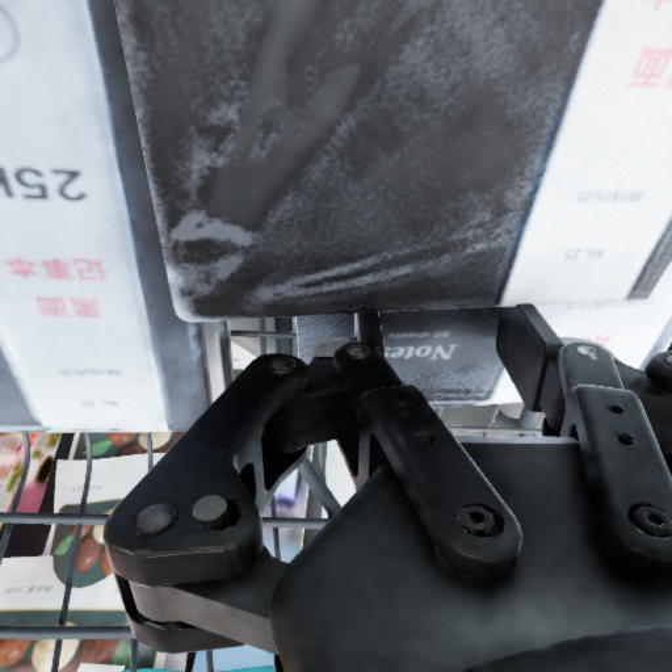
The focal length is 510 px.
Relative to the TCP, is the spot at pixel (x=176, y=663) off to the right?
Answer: no
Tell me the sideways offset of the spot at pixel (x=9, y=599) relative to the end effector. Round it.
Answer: It's 24 centimeters left.
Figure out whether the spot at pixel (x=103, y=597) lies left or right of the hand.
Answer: For the spot at pixel (x=103, y=597), it's left.
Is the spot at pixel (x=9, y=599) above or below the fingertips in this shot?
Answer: In the shot, the spot at pixel (x=9, y=599) is below the fingertips.
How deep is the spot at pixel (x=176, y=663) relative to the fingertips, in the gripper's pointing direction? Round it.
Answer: 4 centimeters along the approach axis.
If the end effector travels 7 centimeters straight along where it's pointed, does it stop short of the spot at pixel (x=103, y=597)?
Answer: no
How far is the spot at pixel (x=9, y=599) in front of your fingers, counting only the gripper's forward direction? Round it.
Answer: Estimated 5 centimeters.
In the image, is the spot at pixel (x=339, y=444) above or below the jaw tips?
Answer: In the image, the spot at pixel (x=339, y=444) is below the jaw tips.
